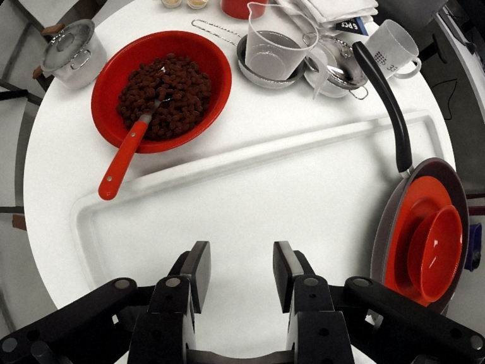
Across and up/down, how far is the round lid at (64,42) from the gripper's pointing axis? Left 25.1 cm / up 22.9 cm
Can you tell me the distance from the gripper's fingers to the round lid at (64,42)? Approx. 34.9 cm
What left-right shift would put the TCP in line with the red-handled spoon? Left 10.2 cm
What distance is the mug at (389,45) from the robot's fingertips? Approx. 36.9 cm
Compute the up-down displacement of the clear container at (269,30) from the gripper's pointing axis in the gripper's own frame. Up 23.2 cm
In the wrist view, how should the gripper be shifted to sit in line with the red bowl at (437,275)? Right 36.2 cm / down 14.6 cm
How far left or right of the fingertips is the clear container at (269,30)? Right 3.7 cm
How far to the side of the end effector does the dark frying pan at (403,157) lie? Right 21.6 cm
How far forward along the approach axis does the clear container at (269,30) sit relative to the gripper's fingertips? Approx. 15.1 cm
